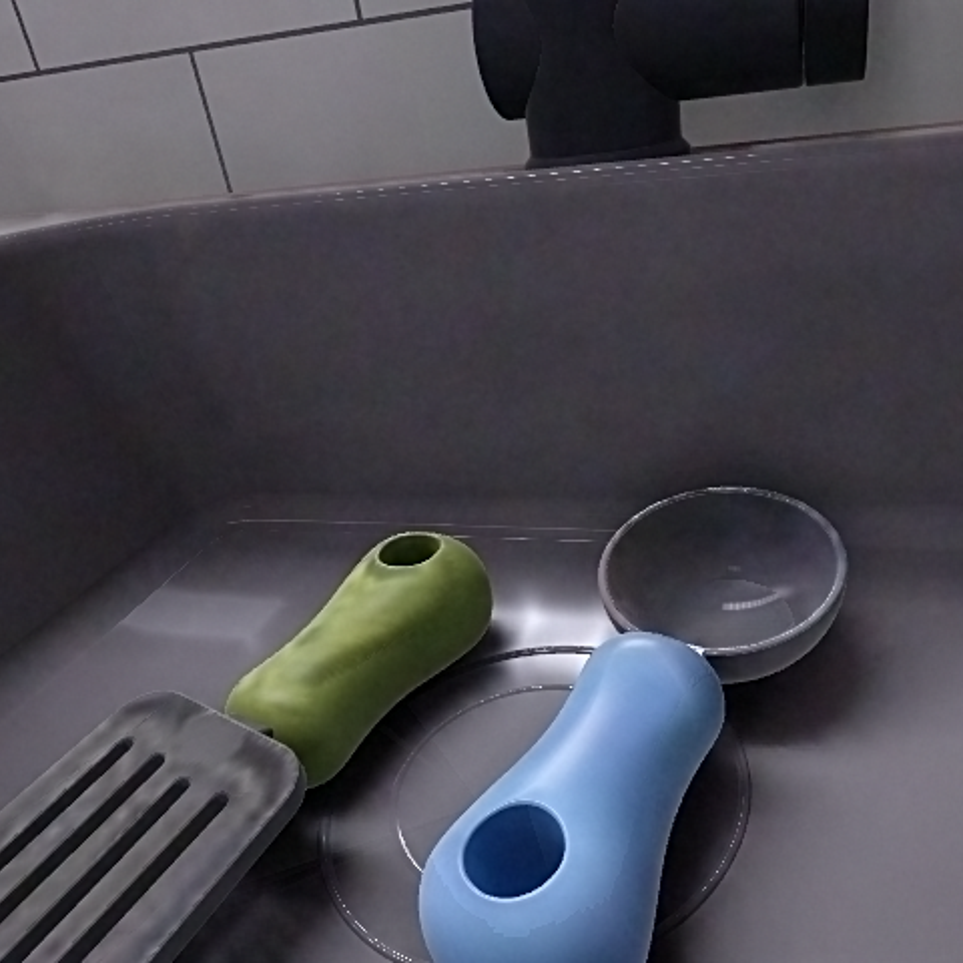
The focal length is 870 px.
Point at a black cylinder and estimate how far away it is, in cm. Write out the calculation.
Location: (845, 31)
Endpoints: (805, 43), (866, 43)
Size in pixels = 866 − 805 = 61 px
Real size ≈ 1.0 cm
Depth = focal length × real size / size in pixels = 870 × 1.0 / 61 = 14.3 cm
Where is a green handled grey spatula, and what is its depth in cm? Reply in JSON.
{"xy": [201, 793], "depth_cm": 10.0}
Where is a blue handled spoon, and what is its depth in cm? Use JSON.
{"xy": [640, 719], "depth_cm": 9.5}
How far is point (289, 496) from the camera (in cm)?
19.4
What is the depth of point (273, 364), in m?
0.181
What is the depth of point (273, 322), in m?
0.177
